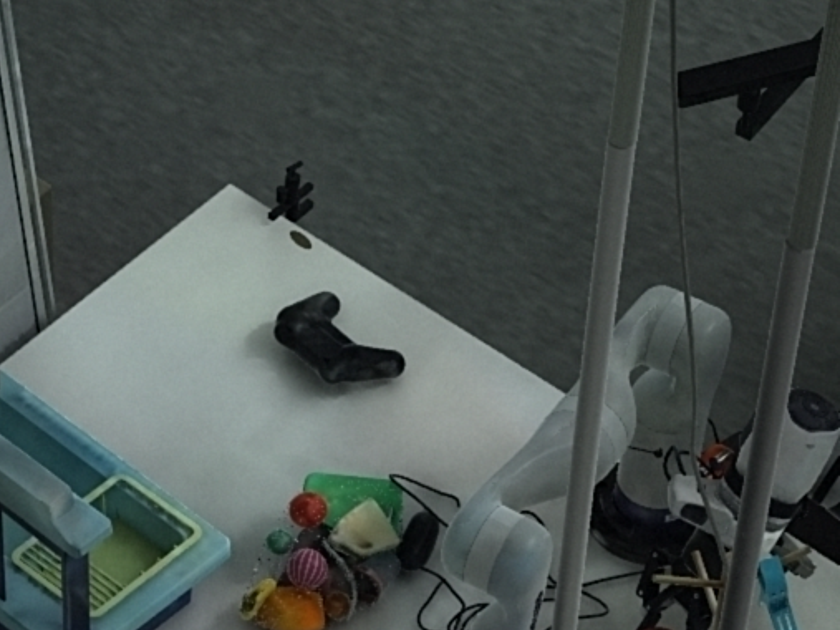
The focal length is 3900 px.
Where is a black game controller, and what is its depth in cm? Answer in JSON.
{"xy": [312, 339], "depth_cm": 473.3}
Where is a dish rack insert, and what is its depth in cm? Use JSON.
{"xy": [115, 567], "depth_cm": 447.9}
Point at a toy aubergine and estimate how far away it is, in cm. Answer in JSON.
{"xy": [415, 557], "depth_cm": 452.2}
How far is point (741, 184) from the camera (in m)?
6.109
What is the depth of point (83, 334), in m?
4.795
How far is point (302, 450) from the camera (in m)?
4.675
